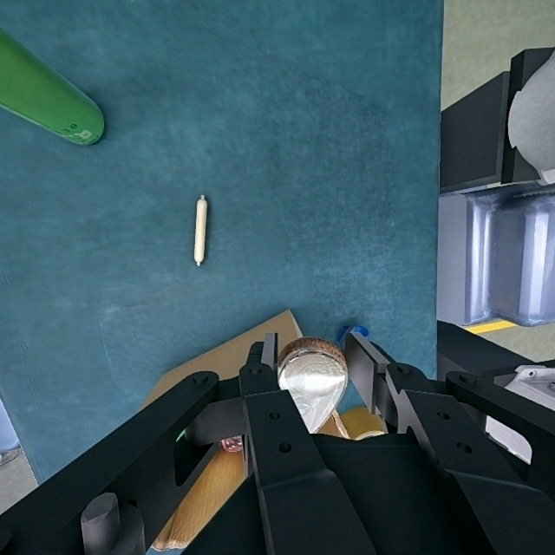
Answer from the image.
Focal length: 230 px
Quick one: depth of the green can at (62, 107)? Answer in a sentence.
The estimated depth of the green can at (62, 107) from the camera is 229 mm.

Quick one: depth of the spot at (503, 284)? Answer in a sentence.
The estimated depth of the spot at (503, 284) from the camera is 412 mm.

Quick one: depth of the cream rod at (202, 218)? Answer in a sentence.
The estimated depth of the cream rod at (202, 218) from the camera is 317 mm.

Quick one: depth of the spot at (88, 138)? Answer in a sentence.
The estimated depth of the spot at (88, 138) from the camera is 280 mm.

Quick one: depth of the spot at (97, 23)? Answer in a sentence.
The estimated depth of the spot at (97, 23) from the camera is 274 mm.

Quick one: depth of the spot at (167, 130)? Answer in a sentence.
The estimated depth of the spot at (167, 130) from the camera is 303 mm.

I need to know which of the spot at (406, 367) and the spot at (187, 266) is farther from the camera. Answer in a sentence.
When the spot at (406, 367) and the spot at (187, 266) are compared by camera distance, the farther is the spot at (187, 266).

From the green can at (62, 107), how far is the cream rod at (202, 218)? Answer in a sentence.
As the crow flies, the green can at (62, 107) to the cream rod at (202, 218) is 167 mm.

